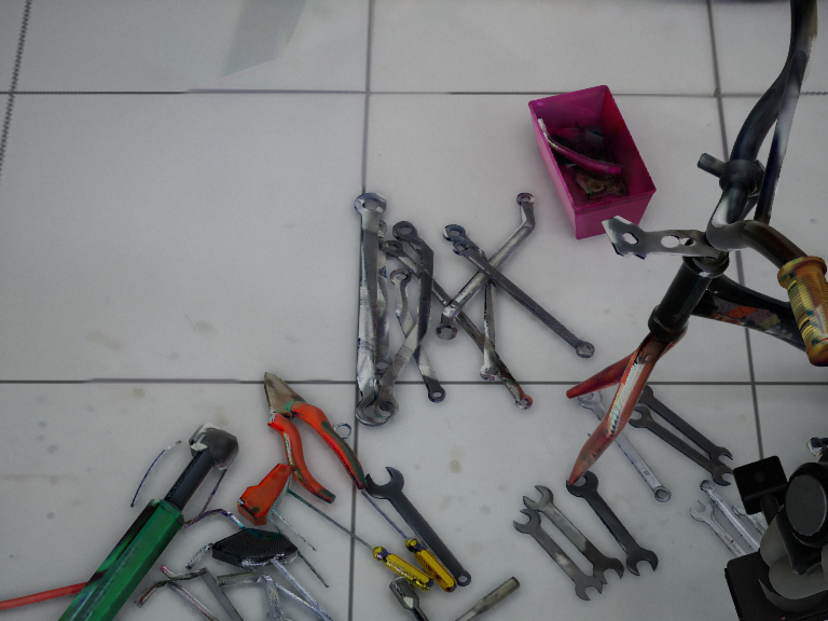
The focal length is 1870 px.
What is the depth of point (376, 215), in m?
2.10
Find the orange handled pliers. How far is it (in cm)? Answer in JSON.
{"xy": [287, 410], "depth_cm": 194.7}
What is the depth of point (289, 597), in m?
1.83
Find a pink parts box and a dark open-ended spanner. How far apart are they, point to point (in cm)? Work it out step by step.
Pink parts box: pixel (624, 151), depth ≈ 210.6 cm
Dark open-ended spanner: pixel (703, 460), depth ≈ 191.7 cm
Difference across the image ≈ 33.8 cm
Depth difference = 210.6 − 191.7 = 18.9 cm
Total distance = √(difference across the image² + depth difference²) = √(33.8² + 18.9²) = 38.7 cm
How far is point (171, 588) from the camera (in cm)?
183.3
